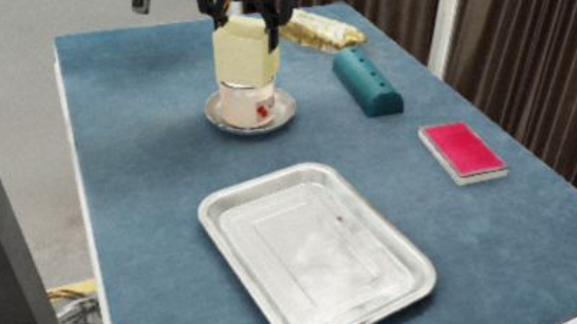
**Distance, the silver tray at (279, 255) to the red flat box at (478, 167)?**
approx. 301mm

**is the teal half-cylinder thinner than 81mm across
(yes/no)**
yes

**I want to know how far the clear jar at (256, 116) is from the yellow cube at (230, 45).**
approx. 109mm

